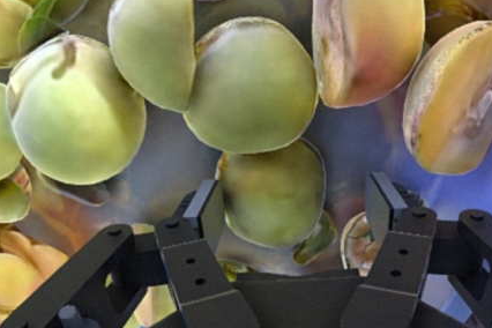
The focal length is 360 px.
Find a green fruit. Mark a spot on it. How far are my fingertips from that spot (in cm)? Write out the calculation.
Where the fingertips would meet: pixel (294, 198), depth ≈ 15.2 cm
Green fruit: pixel (260, 183), depth ≈ 14.5 cm
Ahead = object depth - fingertip depth = 14.5 - 15.2 = -0.7 cm
Right of the fingertips ≈ -1.4 cm
Down from the fingertips ≈ -0.8 cm
Distance = sqrt(ahead^2 + right^2 + down^2) = sqrt((-0.7)^2 + (-1.4)^2 + (-0.8)^2) = 1.8 cm
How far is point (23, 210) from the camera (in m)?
0.153
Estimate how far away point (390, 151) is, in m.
0.164
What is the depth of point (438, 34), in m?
0.123
